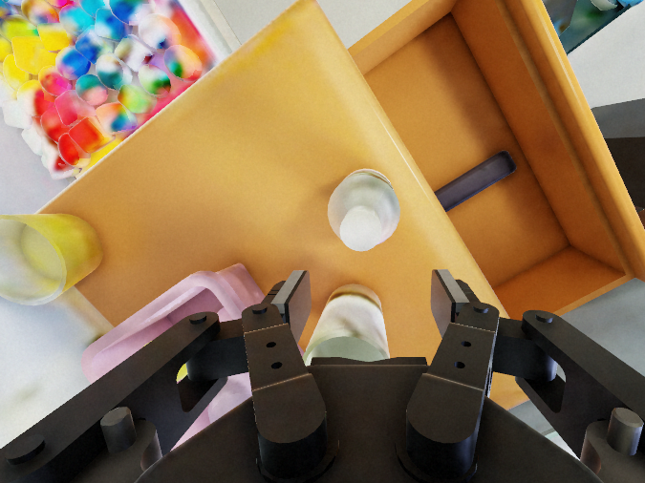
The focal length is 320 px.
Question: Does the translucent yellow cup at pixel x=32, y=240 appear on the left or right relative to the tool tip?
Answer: left

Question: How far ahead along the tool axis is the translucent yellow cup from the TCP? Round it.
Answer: about 18 cm

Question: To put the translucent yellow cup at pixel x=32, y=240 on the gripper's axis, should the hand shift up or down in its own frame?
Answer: down

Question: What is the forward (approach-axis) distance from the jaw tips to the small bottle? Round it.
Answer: about 7 cm

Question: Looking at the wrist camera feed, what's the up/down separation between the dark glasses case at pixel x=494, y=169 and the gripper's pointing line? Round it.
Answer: up by 4 cm

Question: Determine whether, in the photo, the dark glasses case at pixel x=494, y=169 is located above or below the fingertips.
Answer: above

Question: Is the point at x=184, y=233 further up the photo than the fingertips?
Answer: yes

